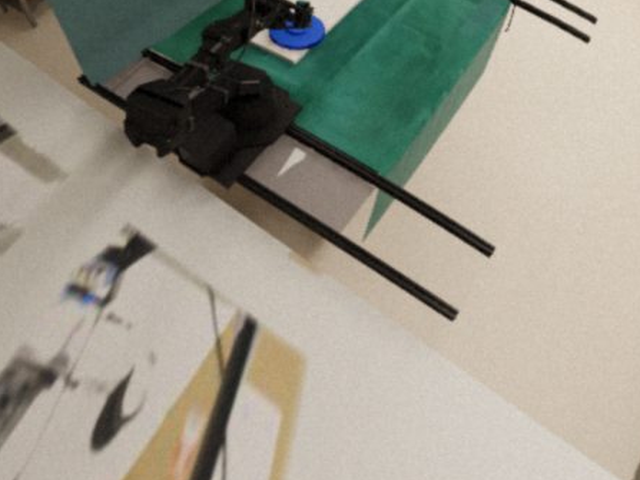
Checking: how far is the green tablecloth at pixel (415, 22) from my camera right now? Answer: Around 124 cm.
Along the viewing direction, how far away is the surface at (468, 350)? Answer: I'd say 161 cm.
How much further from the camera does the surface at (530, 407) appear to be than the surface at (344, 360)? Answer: Depth difference is 63 cm.
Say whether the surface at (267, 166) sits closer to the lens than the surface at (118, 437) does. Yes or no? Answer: No.
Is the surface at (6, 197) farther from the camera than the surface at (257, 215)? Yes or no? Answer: No.
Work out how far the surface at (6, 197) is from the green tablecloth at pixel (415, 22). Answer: Somewhere around 121 cm.
